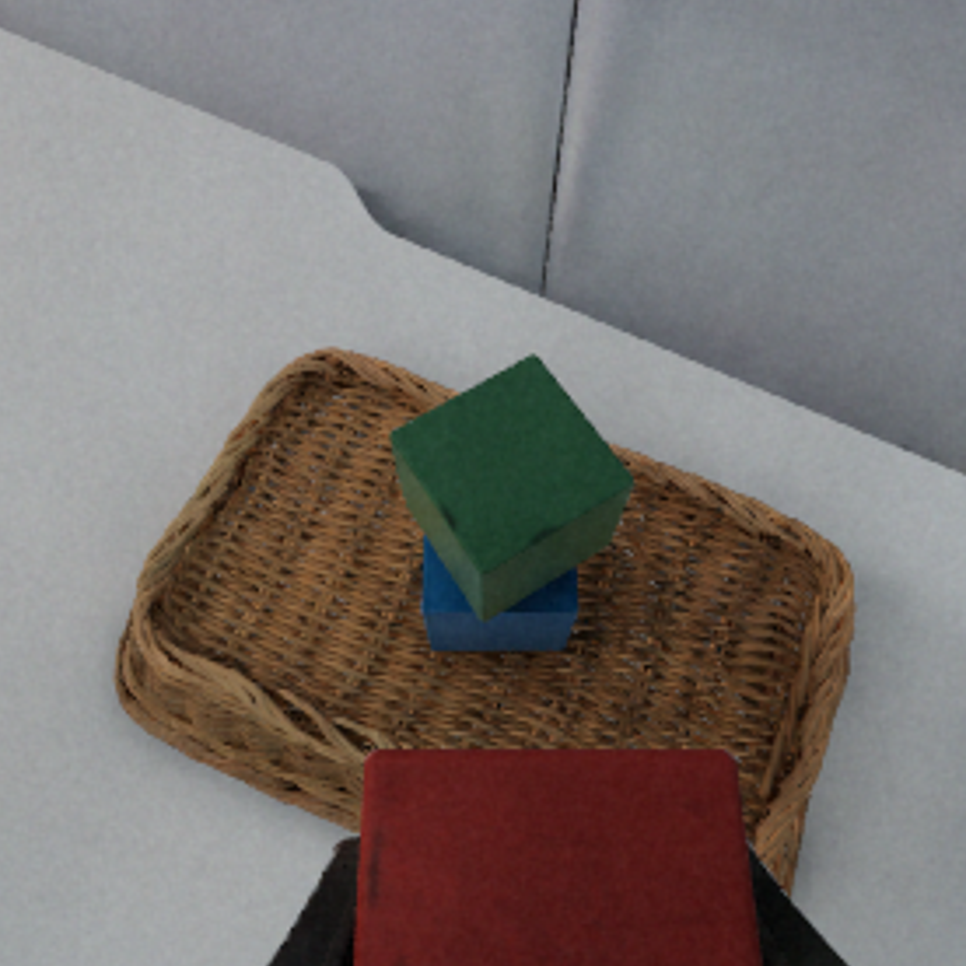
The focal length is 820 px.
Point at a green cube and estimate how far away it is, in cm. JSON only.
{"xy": [512, 516], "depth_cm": 21.5}
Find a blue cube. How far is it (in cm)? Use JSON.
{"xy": [439, 607], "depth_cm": 25.6}
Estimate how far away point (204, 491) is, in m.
0.325
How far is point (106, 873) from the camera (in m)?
0.331
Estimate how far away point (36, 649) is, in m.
0.368
